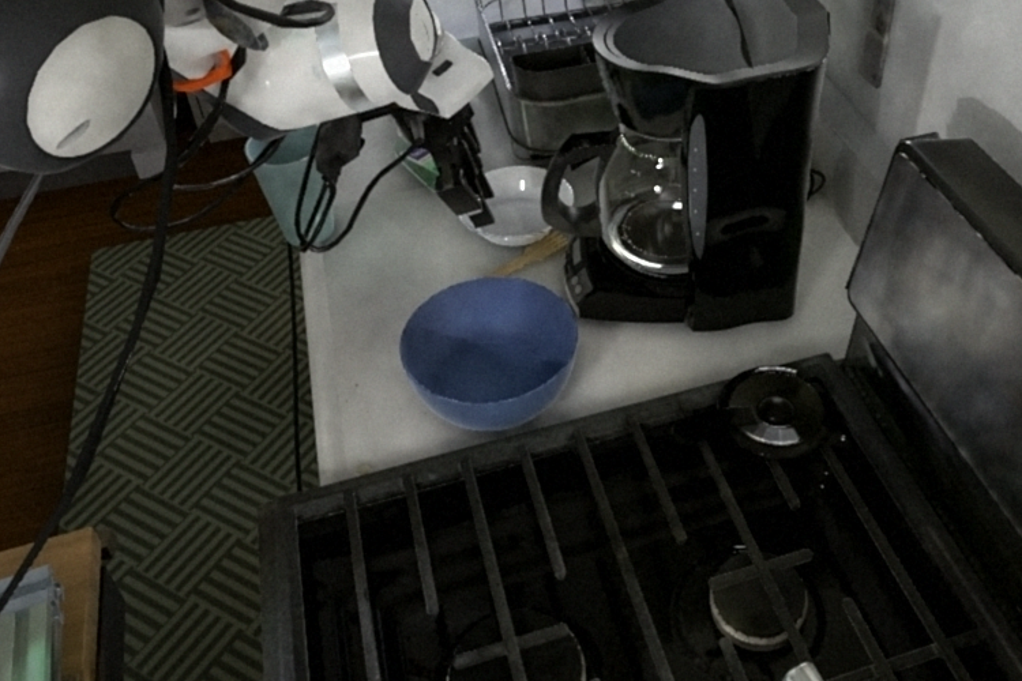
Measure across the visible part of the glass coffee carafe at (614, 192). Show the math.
Real size ≈ 13.5 cm
Edges: (614, 128), (614, 254)
Size in the image = 254 − 128 = 126 px
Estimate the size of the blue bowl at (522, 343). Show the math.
Real size ≈ 17.0 cm
Edges: (399, 353), (576, 353)
Size in the image = 576 − 399 = 177 px
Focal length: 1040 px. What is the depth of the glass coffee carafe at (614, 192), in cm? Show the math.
Distance from the camera = focal length × real size ÷ size in the image = 1040 × 13.5 ÷ 126 = 111.4 cm
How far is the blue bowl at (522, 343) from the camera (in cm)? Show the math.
Distance from the camera = focal length × real size ÷ size in the image = 1040 × 17.0 ÷ 177 = 99.9 cm
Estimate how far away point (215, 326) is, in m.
2.39
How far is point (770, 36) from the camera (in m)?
0.95
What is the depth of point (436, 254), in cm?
119.6
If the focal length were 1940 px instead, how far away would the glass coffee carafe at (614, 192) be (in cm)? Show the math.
Distance from the camera = focal length × real size ÷ size in the image = 1940 × 13.5 ÷ 126 = 207.9 cm
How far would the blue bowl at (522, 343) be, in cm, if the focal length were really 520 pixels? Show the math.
Distance from the camera = focal length × real size ÷ size in the image = 520 × 17.0 ÷ 177 = 49.9 cm
